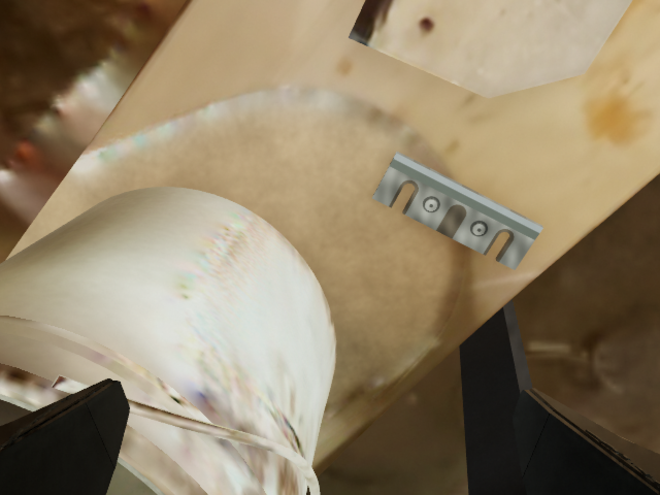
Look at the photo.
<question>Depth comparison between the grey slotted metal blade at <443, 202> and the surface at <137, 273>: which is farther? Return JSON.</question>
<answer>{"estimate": "grey slotted metal blade at <443, 202>"}</answer>
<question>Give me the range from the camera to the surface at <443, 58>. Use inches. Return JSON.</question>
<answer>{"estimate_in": 11.4}</answer>
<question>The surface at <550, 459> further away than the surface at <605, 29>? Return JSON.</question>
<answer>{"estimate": false}</answer>
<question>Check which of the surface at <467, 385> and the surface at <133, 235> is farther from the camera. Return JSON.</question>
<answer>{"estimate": "surface at <467, 385>"}</answer>
